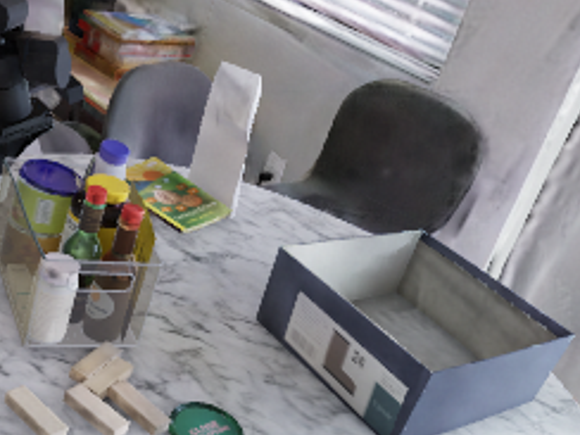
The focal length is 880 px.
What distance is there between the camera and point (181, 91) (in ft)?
6.657

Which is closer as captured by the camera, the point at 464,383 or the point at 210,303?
the point at 464,383

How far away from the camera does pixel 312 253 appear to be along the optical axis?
1252 mm

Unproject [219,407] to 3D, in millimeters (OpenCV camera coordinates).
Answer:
(-83, 220, 1048)

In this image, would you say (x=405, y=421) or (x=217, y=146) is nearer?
(x=405, y=421)

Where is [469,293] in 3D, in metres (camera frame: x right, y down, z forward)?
(0.256, 0.108, 1.362)

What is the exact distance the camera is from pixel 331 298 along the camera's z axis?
3.736 ft

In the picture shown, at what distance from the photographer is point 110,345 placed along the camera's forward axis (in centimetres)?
105.2

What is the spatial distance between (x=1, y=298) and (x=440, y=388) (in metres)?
0.539

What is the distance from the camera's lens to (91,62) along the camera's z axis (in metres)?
2.880

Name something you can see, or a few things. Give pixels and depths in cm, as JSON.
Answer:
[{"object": "white package", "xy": [241, 108], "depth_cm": 143.7}, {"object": "clear plastic bin", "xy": [67, 305], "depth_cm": 100.7}, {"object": "dark box", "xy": [417, 367], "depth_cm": 105.6}]

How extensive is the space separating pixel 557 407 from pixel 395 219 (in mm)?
1161

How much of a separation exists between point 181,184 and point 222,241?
0.513ft

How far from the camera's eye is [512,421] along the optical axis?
1240 mm

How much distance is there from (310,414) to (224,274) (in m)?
0.299

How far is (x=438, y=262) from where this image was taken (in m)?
1.395

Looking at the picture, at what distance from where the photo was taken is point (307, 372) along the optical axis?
1.176 meters

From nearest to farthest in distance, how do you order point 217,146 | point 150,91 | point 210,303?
point 210,303 → point 217,146 → point 150,91
